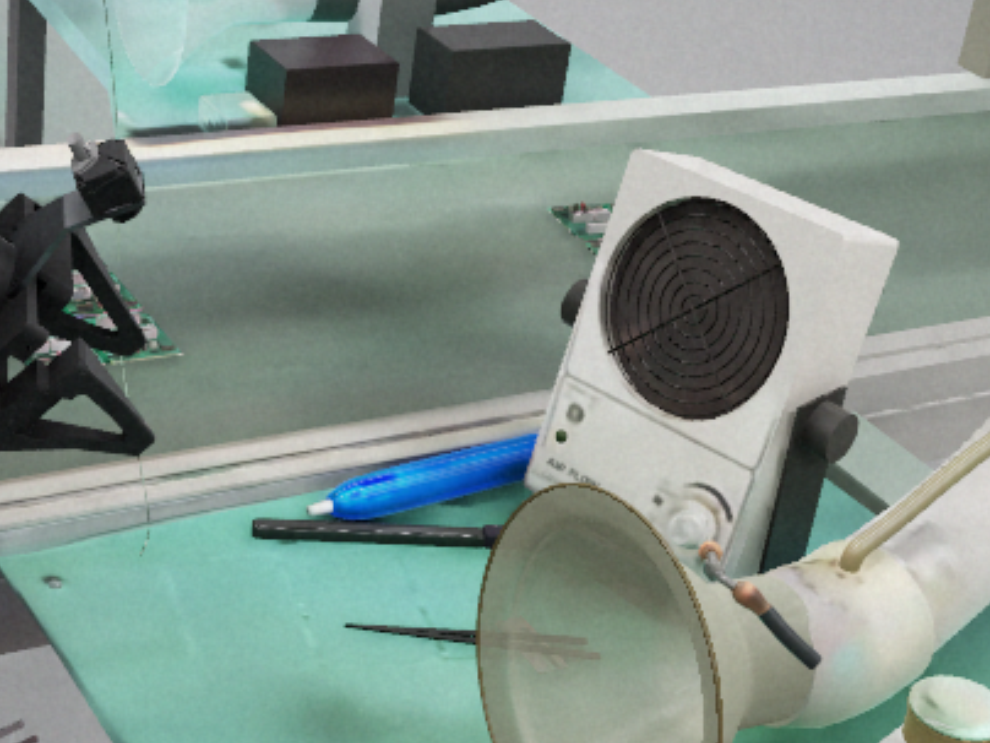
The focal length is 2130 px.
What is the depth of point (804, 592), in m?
1.02
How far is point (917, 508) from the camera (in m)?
1.06
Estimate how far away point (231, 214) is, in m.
1.61
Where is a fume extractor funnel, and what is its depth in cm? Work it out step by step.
Location: (628, 638)
Edges: (554, 485), (742, 727)
Span in the image = sqrt((742 - 554)**2 + (727 - 485)**2) = 306 px
Real span ~ 13.9 cm
Distance = focal length * real span / span in the image = 2130 * 13.9 / 306 = 96.8 cm
